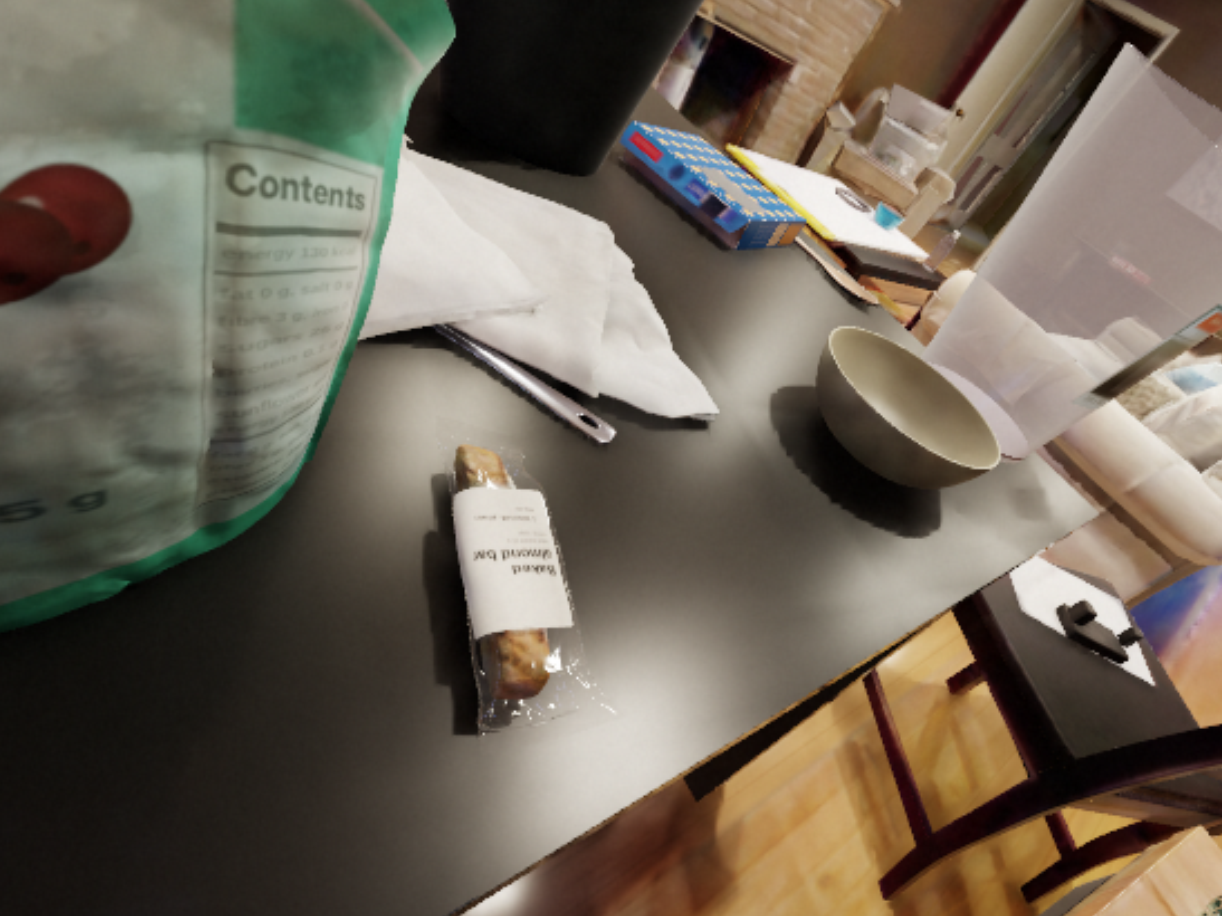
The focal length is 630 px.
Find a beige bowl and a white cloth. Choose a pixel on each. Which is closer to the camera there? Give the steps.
Beige bowl: at (861, 385), depth ≈ 56.3 cm
White cloth: at (559, 251), depth ≈ 46.3 cm
Depths: 46.3 < 56.3
Answer: white cloth
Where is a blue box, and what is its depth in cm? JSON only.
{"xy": [724, 208], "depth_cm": 69.4}
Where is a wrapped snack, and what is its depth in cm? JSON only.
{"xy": [532, 707], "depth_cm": 21.9}
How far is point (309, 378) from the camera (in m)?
0.208
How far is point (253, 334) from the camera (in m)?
0.173
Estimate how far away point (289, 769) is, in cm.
19.3
